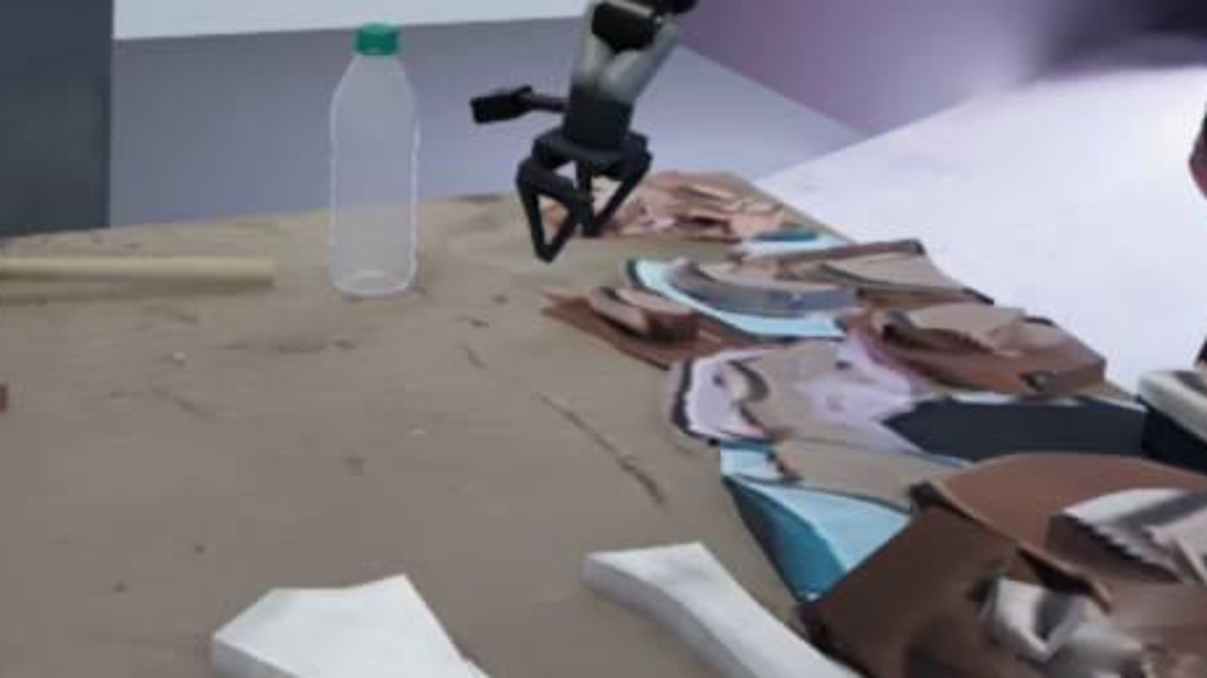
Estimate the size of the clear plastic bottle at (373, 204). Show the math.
Real span ≈ 20.6 cm
Opposite edges: (371, 293), (377, 55)
Span in pixels = √((377 - 371)² + (293 - 55)²) = 238 px
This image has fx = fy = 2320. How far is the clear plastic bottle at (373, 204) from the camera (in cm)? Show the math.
Depth = focal length × real span / span in pixels = 2320 × 20.6 / 238 = 200.8 cm
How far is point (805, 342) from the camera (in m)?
1.901
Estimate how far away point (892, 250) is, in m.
2.166
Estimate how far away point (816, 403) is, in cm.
183.8
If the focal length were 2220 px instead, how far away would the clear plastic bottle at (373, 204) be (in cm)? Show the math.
Depth = focal length × real span / span in pixels = 2220 × 20.6 / 238 = 192.2 cm
